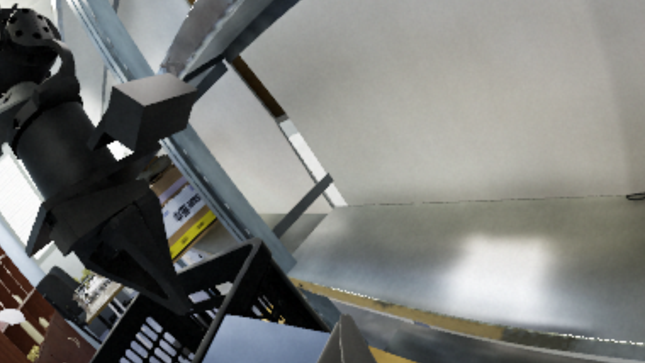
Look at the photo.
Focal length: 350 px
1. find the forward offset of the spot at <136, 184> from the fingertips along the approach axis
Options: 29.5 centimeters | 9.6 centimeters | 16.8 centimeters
9.6 centimeters
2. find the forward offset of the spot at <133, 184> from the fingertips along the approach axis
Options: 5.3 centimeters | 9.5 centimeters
9.5 centimeters
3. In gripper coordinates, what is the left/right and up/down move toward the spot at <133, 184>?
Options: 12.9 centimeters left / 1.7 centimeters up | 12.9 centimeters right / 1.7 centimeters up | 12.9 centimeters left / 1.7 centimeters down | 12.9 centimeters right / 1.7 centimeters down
12.9 centimeters left / 1.7 centimeters up
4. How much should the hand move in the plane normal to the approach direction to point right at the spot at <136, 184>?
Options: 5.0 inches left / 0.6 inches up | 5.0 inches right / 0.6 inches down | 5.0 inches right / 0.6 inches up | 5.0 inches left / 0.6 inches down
5.0 inches left / 0.6 inches up
